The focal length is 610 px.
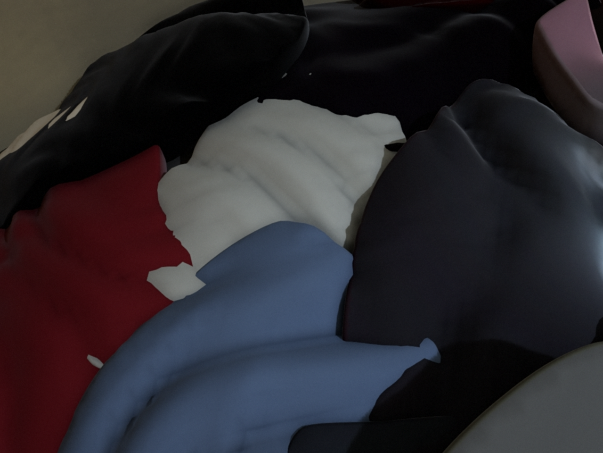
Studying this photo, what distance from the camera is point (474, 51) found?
361 mm

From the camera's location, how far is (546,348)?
0.241 meters

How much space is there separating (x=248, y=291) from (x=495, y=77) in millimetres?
210

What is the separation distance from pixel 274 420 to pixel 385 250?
0.084m

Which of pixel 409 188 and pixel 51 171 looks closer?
pixel 409 188

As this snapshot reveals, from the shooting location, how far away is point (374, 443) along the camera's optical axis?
0.721 feet

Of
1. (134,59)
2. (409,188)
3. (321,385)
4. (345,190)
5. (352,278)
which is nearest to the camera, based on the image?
(321,385)

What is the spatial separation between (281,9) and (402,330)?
0.280 metres

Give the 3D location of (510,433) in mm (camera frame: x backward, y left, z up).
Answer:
(-183, -63, -62)

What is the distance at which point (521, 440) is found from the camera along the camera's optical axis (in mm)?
182

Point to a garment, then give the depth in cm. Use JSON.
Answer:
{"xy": [204, 82], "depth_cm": 35.5}

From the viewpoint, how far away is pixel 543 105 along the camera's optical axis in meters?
0.331

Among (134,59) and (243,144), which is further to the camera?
(134,59)

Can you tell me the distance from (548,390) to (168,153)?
252 mm

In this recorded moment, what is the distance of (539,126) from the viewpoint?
311 millimetres

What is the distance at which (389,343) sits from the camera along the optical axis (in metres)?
0.243

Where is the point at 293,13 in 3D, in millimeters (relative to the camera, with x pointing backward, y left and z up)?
(-429, 6, 150)

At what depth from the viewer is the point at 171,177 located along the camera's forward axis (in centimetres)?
32.8
